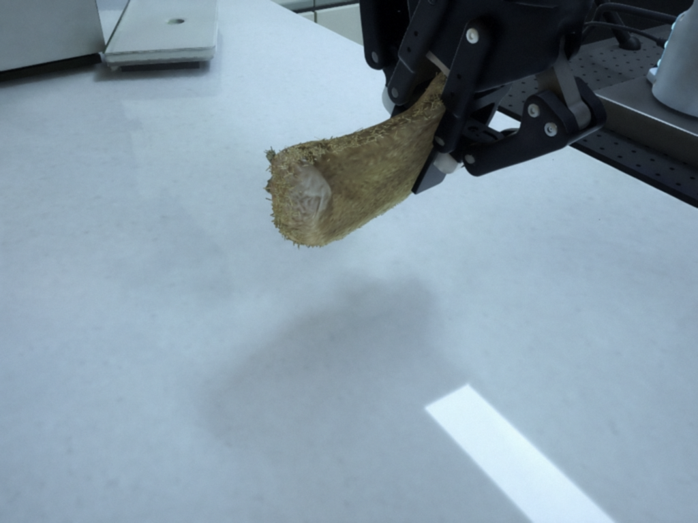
pixel [651, 176]/pixel [493, 296] farther from lens = pixel [651, 176]
point-to-point distance pixel [651, 176]–pixel [246, 435] = 59 centimetres
pixel [383, 207] distance from lens = 32 centimetres
nearer item, pixel [288, 244] vs pixel [287, 368] = pixel [287, 368]
pixel [246, 435] observed depth = 26 centimetres
sensor-to-pixel [135, 390] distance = 28 centimetres
